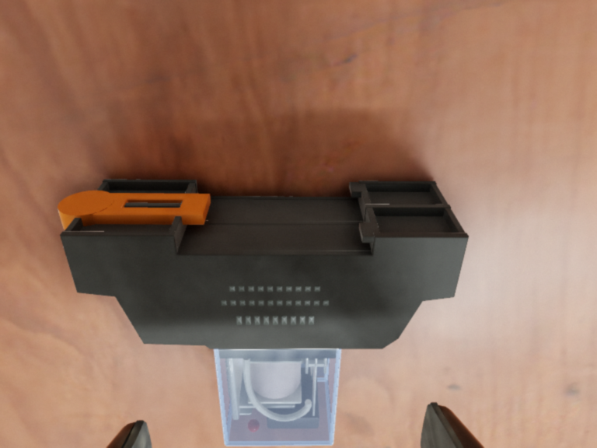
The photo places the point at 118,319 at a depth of 0.12 meters.
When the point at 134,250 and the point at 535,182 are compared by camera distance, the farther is the point at 535,182.
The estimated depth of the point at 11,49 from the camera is 0.09 meters.
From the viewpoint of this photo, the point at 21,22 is 0.09 meters away.
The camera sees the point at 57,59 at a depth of 0.09 meters.
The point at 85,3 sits 0.08 meters from the camera.
